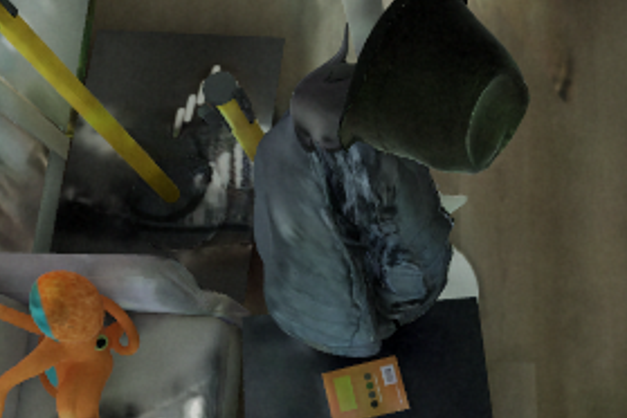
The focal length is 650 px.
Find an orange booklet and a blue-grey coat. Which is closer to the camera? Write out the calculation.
Orange booklet: at (371, 394), depth ≈ 160.0 cm
Blue-grey coat: at (326, 295), depth ≈ 97.6 cm
Depths: 97.6 < 160.0
Closer: blue-grey coat
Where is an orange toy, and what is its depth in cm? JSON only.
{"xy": [79, 362], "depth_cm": 158.0}
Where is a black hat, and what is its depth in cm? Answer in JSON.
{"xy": [446, 88], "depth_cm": 58.6}
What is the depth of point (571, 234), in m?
2.008
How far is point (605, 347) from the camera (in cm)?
190.5
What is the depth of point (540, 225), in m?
2.034
